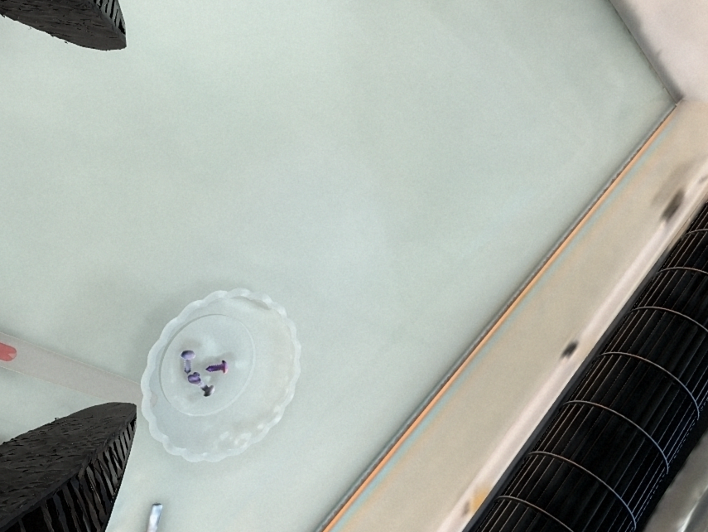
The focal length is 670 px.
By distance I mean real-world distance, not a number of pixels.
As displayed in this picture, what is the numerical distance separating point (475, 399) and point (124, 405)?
297 mm

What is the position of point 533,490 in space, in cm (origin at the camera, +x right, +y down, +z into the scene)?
(12.1, 15.1, 44.1)

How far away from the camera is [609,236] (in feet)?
1.66

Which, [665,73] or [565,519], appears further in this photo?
[665,73]

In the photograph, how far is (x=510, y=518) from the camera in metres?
0.43

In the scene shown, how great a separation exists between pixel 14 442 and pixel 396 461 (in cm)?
30.1

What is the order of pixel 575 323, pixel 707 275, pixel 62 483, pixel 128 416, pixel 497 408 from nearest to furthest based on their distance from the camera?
pixel 62 483 < pixel 128 416 < pixel 497 408 < pixel 575 323 < pixel 707 275

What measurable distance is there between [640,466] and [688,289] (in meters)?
0.16

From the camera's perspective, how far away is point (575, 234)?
0.52 m

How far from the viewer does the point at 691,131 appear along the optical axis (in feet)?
1.87

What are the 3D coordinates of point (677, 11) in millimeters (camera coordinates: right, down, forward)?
(279, -219, 571)

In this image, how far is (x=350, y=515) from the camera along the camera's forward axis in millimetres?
406

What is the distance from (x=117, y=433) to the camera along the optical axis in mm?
162

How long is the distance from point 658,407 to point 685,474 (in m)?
0.06

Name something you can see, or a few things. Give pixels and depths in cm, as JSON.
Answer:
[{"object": "small clear dish", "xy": [238, 400], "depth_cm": 34.8}]

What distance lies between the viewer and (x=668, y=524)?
397mm

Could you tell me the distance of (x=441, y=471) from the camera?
1.327ft
